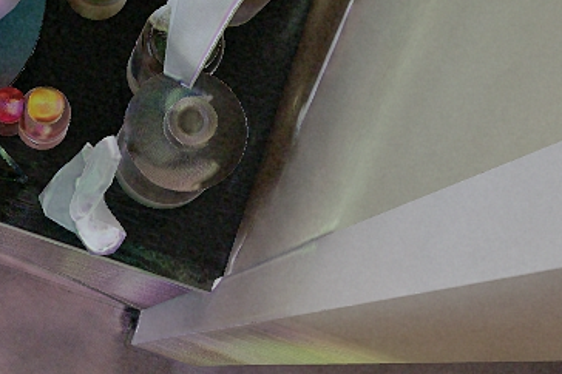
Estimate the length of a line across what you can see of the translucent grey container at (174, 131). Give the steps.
Actual size ≈ 14.9 cm
Opposite edges: (123, 131), (246, 131)
Size in pixels = 246 - 123 = 123 px
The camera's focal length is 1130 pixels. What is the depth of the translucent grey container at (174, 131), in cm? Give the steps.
Distance from the camera = focal length × actual size / size in pixels = 1130 × 14.9 / 123 = 136.9 cm
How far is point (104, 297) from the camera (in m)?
2.274
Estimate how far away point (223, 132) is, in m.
1.347
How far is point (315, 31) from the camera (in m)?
1.503
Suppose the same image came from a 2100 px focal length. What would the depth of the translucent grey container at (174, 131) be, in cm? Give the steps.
Distance from the camera = focal length × actual size / size in pixels = 2100 × 14.9 / 123 = 254.4 cm
